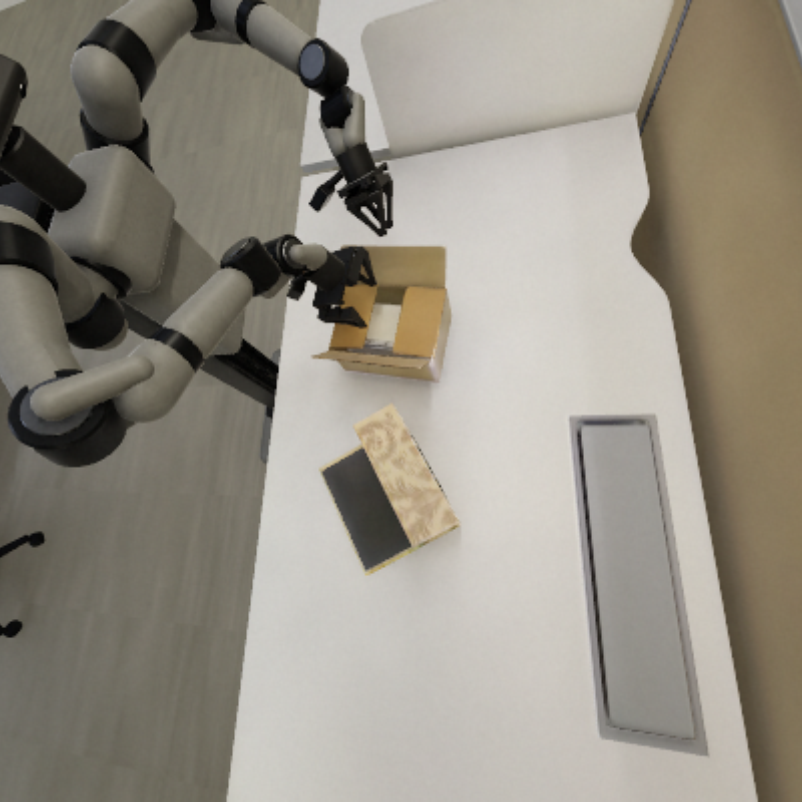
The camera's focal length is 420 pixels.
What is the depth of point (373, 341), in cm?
84.6
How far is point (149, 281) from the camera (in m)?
0.665
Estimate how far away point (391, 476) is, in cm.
70.8
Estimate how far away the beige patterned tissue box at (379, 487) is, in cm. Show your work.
Real size ≈ 23.3 cm
Edge pixels: (357, 445), (414, 551)
Size in pixels = sqrt((414 - 357)^2 + (551 - 445)^2) = 120 px
Depth = focal length * real size / size in pixels = 420 * 23.3 / 120 = 81.5 cm
